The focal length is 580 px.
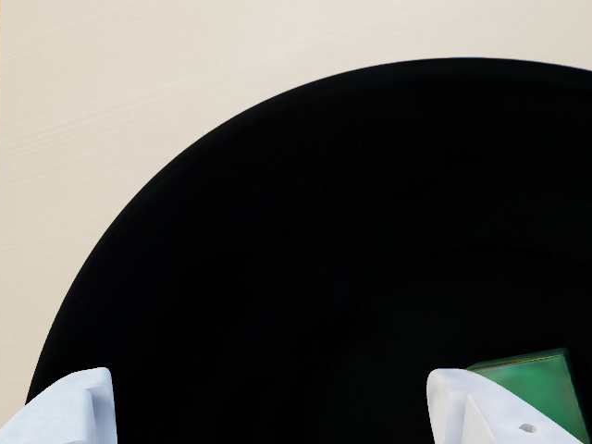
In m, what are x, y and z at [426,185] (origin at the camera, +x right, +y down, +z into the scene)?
(0.023, -0.007, 0.104)

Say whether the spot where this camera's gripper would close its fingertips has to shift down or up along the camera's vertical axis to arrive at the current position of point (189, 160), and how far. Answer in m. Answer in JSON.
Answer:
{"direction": "up", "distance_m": 0.030}

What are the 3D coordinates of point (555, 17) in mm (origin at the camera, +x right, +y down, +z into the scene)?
(64, -51, 145)

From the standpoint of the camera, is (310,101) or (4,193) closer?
(310,101)

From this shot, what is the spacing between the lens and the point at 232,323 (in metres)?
0.122

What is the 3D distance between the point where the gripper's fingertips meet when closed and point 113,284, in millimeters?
38

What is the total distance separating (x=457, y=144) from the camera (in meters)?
0.087

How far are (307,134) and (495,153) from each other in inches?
1.11

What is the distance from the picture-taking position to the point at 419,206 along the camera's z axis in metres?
0.115

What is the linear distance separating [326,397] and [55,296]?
4.41 inches

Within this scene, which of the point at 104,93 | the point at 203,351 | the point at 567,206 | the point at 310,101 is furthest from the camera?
the point at 104,93

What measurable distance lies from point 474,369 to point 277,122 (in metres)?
0.068

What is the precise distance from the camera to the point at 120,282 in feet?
0.315

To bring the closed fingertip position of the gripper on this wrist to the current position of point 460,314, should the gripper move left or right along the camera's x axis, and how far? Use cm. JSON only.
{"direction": "right", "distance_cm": 3.8}

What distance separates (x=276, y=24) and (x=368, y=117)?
4.36 inches

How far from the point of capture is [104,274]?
93 millimetres

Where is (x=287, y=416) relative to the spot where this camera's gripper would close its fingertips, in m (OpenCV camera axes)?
(-0.003, 0.029, 0.072)

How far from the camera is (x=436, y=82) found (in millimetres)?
71

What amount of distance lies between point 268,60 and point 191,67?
0.096ft

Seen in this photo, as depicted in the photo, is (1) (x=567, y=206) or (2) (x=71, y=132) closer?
(1) (x=567, y=206)

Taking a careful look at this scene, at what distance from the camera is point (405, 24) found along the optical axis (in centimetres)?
16.2

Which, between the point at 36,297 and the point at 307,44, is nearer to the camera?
the point at 307,44

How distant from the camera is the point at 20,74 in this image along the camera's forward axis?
0.232 meters

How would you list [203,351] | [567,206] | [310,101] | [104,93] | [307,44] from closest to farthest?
[310,101] → [567,206] → [203,351] → [307,44] → [104,93]

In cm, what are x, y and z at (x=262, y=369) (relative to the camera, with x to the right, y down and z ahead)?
(-0.8, 3.5, 13.7)

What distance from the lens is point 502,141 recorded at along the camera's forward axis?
0.270ft

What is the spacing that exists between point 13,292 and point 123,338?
0.140 m
